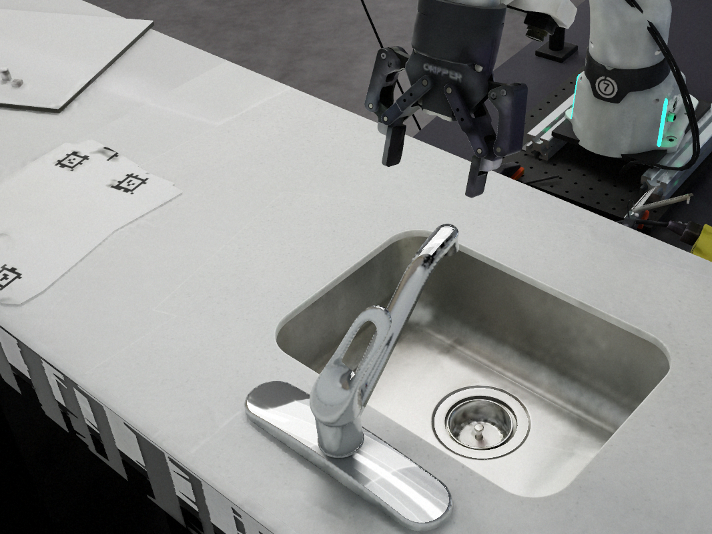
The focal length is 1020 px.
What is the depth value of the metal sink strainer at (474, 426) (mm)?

1246

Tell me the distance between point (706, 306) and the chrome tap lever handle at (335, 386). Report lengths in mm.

458

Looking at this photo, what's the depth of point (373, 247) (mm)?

1246

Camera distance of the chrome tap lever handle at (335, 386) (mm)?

922

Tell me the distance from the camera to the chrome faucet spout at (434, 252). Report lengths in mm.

1001

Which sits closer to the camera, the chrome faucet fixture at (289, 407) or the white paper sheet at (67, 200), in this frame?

chrome faucet fixture

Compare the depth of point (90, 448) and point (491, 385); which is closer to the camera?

point (90, 448)

